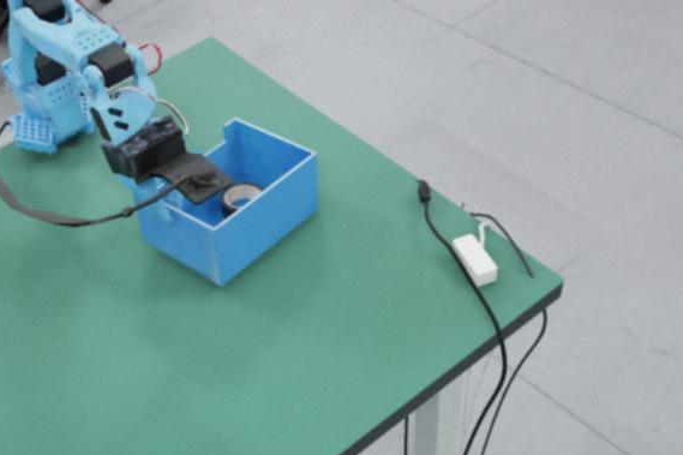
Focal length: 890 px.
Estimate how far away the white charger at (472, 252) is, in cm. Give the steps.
True size ≈ 5.7 cm
Endpoints: (462, 236), (490, 281)
Size in pixels = sqrt((490 - 462)^2 + (281 - 236)^2) = 53 px
Distance = focal length * true size / size in pixels = 890 * 5.7 / 53 = 95.7 cm
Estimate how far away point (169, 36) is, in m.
2.684
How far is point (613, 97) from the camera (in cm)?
222.7
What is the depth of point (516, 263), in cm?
91.4
